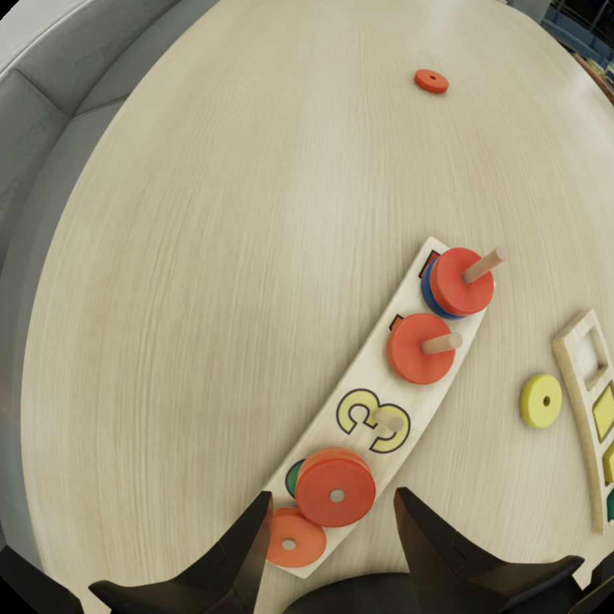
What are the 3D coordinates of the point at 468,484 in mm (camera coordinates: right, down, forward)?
(99, 112, 137)

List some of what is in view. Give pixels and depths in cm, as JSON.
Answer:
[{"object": "red ring", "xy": [447, 267], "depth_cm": 13.4}, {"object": "wooden slotted tray", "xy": [583, 333], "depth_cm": 14.2}, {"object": "blue ring", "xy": [431, 301], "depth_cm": 14.3}, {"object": "yellow ring", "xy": [548, 390], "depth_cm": 13.8}]

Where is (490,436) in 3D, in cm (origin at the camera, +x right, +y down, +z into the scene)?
(11.5, 8.3, 14.4)

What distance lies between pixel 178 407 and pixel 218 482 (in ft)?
0.16

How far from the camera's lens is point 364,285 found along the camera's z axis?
0.17 meters

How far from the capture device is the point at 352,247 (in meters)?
0.17

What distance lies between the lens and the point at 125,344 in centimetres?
16.1

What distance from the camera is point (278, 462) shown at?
0.474 feet

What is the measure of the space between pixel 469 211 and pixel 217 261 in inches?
7.10

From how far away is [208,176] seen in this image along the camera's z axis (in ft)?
0.62

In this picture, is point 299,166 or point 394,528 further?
point 299,166

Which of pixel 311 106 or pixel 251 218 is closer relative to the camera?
pixel 251 218

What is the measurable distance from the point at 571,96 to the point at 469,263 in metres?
0.51

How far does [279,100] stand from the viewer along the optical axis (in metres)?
0.21

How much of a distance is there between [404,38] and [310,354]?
16.29 inches

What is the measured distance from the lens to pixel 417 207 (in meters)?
0.18

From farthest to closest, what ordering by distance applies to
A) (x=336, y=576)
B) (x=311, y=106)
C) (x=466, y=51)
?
(x=466, y=51) → (x=311, y=106) → (x=336, y=576)

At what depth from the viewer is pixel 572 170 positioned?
7.77 inches
